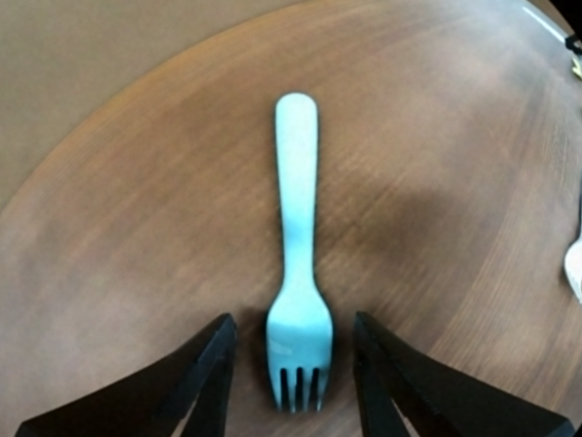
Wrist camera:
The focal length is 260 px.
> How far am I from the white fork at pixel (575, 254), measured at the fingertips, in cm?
20.2 cm
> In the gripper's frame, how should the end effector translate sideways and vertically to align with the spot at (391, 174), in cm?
5.0 cm to the right / 4.7 cm up
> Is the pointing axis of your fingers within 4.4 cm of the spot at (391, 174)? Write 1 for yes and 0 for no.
0
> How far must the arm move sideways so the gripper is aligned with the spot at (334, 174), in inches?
0.8 in to the right
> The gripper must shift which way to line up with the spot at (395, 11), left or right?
right
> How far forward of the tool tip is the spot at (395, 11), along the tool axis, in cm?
18.6 cm
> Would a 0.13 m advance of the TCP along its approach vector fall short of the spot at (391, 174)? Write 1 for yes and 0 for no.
0
